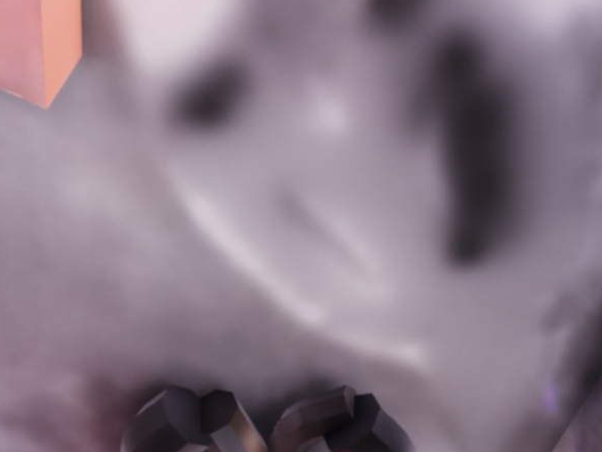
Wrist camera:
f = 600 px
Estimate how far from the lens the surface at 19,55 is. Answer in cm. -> 6.3 cm
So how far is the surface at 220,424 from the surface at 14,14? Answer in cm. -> 8.1 cm
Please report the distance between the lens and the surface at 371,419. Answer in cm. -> 11.1 cm
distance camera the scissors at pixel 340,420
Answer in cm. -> 11.5 cm
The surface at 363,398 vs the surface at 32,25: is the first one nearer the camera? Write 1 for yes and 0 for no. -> 0
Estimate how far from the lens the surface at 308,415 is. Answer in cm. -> 11.8 cm
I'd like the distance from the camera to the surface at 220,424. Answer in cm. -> 11.4 cm
